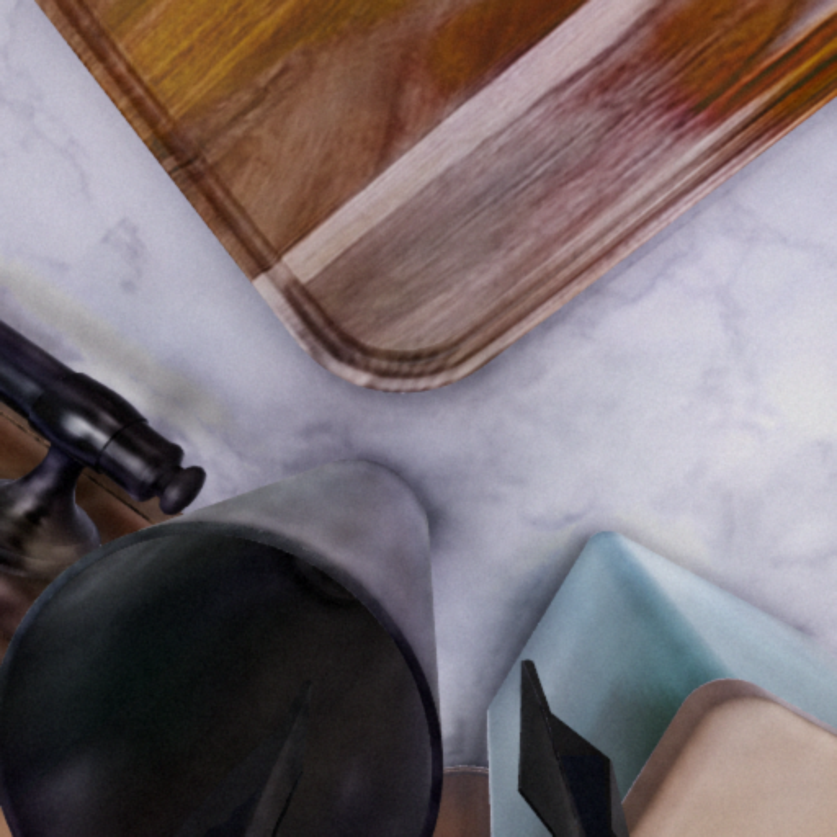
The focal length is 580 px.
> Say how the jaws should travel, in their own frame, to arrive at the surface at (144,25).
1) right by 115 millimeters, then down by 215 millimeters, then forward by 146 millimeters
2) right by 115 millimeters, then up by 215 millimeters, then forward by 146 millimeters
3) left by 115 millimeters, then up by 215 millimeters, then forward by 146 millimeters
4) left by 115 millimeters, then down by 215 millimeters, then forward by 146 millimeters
3
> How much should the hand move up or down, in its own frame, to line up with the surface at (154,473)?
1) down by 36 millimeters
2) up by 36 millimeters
2
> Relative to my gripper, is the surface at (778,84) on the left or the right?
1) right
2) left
1
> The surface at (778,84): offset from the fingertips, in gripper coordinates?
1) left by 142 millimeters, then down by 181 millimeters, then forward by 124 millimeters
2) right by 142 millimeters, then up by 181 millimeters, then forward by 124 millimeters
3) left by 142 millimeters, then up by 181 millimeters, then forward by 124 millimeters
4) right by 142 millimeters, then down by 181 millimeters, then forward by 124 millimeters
2
